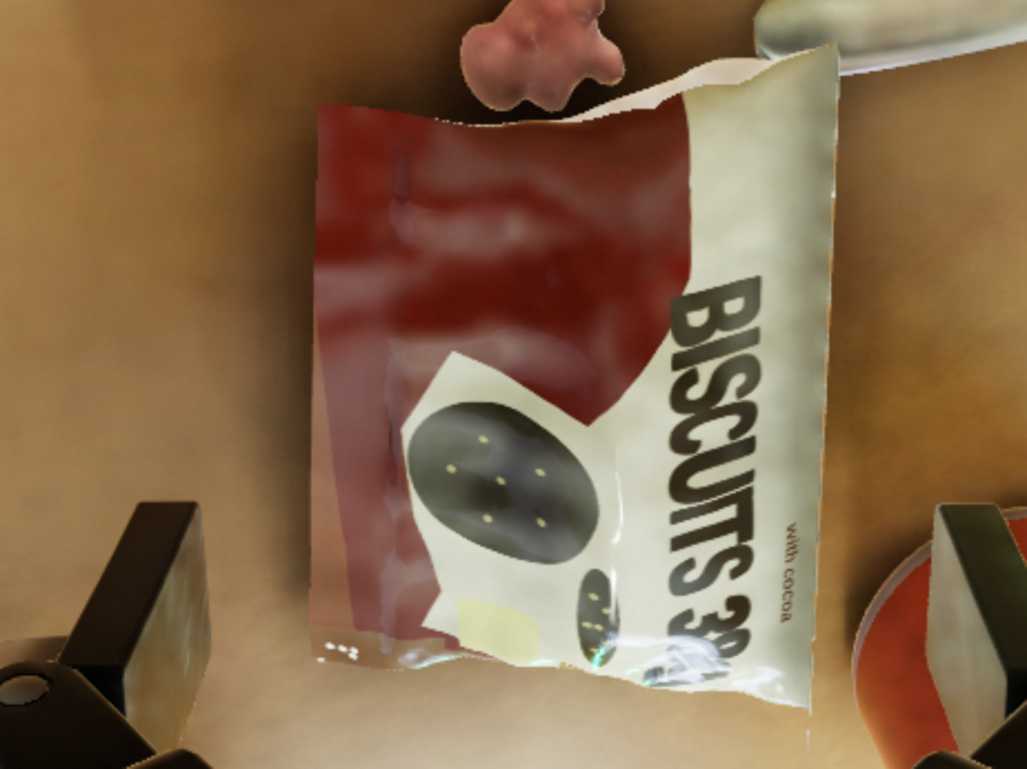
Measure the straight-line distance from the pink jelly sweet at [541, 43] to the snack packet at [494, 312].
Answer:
3.6cm
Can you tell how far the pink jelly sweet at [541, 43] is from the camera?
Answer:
22.6cm
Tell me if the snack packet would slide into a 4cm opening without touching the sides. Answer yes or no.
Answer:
No
